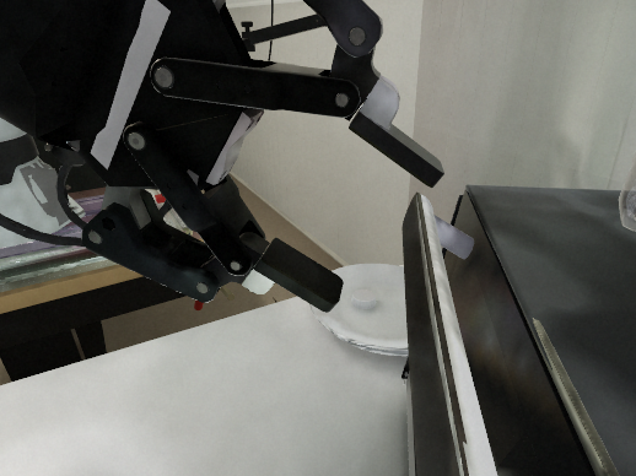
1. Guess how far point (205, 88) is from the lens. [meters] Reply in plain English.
It's roughly 0.143 m from the lens.
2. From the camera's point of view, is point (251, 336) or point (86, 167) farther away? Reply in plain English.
I'd go with point (86, 167).
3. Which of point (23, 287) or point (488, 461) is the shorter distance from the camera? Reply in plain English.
Closer: point (488, 461)
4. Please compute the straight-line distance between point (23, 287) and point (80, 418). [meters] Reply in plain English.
I get 0.368 m.
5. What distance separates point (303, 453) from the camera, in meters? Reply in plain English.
Point (303, 453) sits about 0.335 m away.
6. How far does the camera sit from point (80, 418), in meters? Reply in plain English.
It's roughly 0.372 m from the lens.
